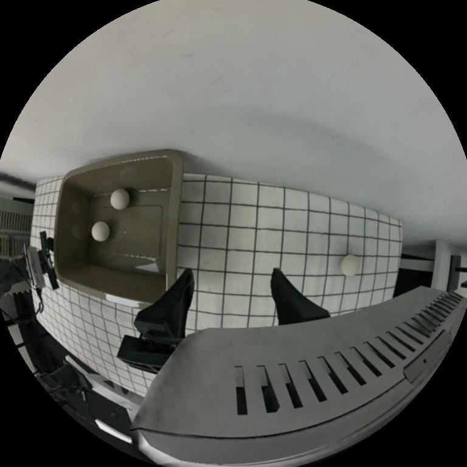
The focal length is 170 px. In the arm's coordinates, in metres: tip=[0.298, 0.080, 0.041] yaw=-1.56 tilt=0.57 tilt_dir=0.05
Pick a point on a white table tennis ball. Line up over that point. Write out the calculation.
White table tennis ball: at (352, 266)
Going straight down, the gripper lands at: (235, 260)
Gap right in the image ≈ 0.209 m
Gap up in the image ≈ -0.014 m
Image right, in the arm's axes = (cos(yaw), sin(yaw)) = (cos(-1.56), sin(-1.56)) = (0.011, -1.000)
Image up, in the arm's axes = (-sin(yaw), cos(yaw)) = (1.000, 0.011)
Move = gap right × image right + gap up × image up = 0.209 × (0.011, -1.000) + (-0.014) × (1.000, 0.011) = (-0.012, -0.209) m
Target = tip + move = (0.298, 0.080) + (-0.012, -0.209) = (0.286, -0.129) m
Length of the move = √((-0.012)² + (-0.209)²) = 0.209 m
Lined up before moving (within 0.02 m)? 0.209 ≥ 0.02, so no
